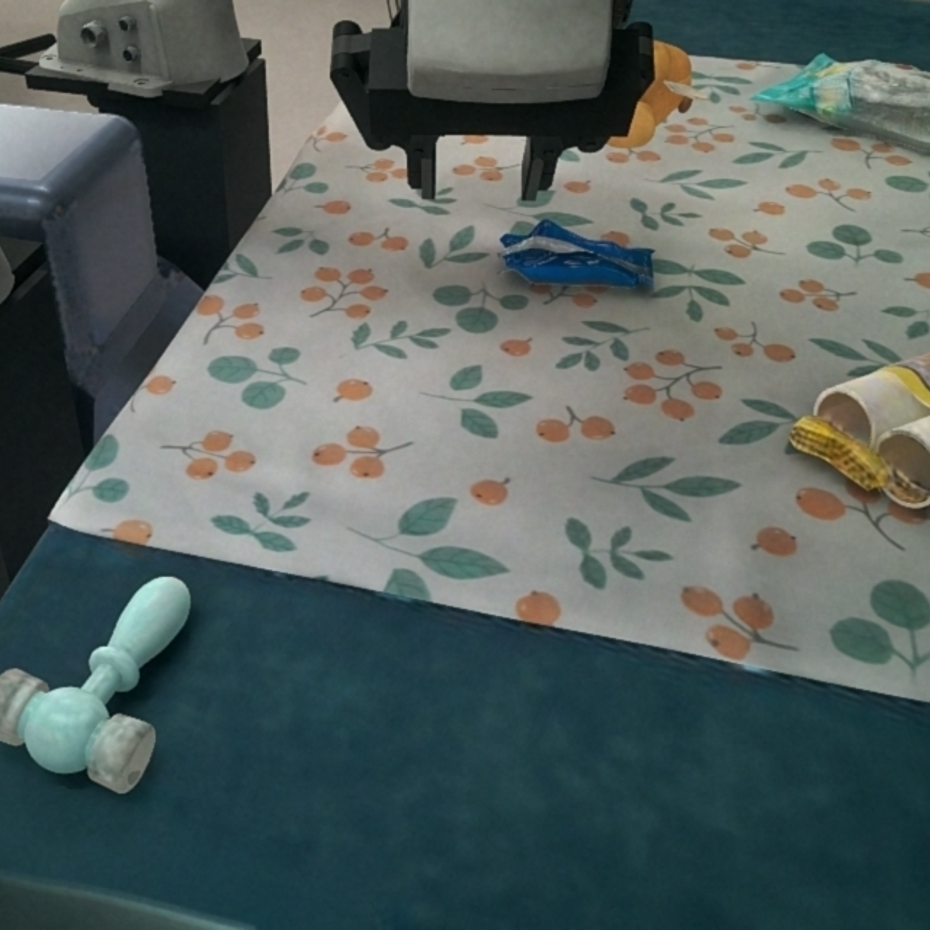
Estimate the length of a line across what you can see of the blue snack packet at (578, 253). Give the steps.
True size ≈ 11.7 cm
Edge pixels: (502, 250), (650, 257)
Size in the image = √((650 - 502)² + (257 - 250)²) = 148 px
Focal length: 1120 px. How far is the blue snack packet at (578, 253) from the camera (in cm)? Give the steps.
Depth = focal length × true size / size in the image = 1120 × 11.7 / 148 = 88.5 cm
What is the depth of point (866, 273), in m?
0.875
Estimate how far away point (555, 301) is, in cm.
84.6
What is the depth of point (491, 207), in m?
0.968
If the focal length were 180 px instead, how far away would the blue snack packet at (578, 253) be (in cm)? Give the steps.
Depth = focal length × true size / size in the image = 180 × 11.7 / 148 = 14.2 cm
